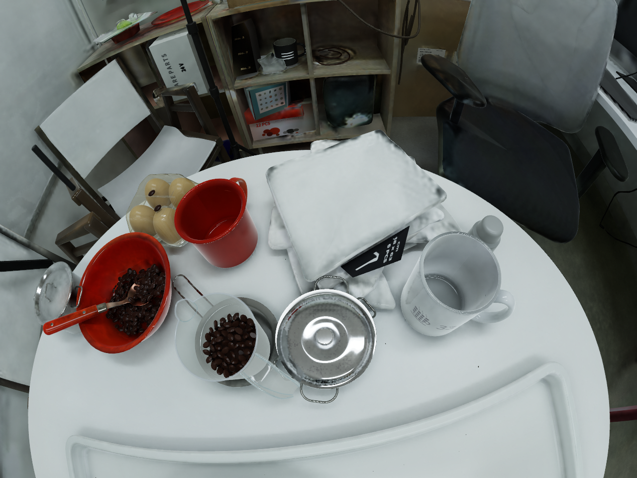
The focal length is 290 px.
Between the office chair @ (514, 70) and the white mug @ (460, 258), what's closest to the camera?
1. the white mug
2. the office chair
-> 1
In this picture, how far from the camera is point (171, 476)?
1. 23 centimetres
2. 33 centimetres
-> 1
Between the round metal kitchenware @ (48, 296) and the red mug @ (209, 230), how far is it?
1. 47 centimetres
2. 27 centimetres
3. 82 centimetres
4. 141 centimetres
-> 2
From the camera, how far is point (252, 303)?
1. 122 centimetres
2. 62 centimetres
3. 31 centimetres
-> 3
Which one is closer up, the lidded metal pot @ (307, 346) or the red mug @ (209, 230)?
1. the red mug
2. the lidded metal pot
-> 2
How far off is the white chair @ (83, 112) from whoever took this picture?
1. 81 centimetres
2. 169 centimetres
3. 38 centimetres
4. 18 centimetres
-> 1
